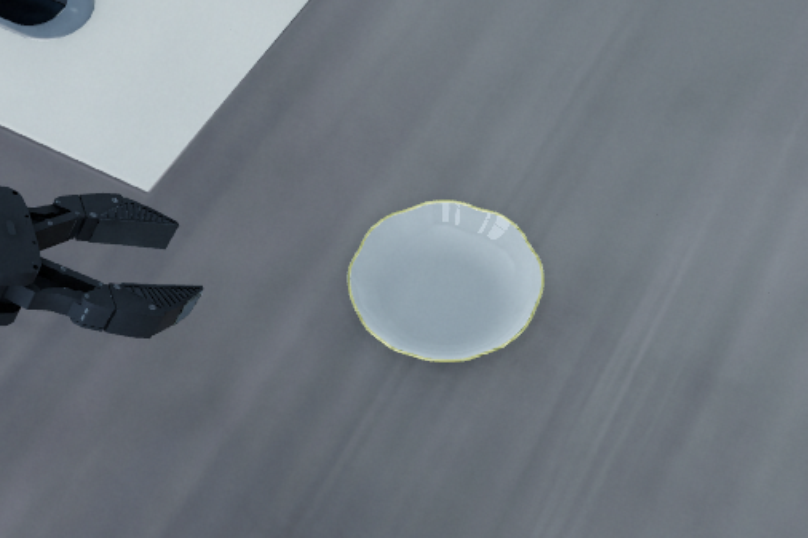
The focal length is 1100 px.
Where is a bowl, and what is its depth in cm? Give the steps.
Pixel: (468, 291)
Opposite edges: (354, 254), (536, 309)
Apparent size = √((536 - 354)² + (309 - 254)²) = 190 px
Physical size ≈ 15.4 cm
Distance = focal length · physical size / apparent size = 1100 · 15.4 / 190 = 89.2 cm
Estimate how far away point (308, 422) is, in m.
0.86
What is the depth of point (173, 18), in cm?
114.1
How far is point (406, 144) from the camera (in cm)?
100.7
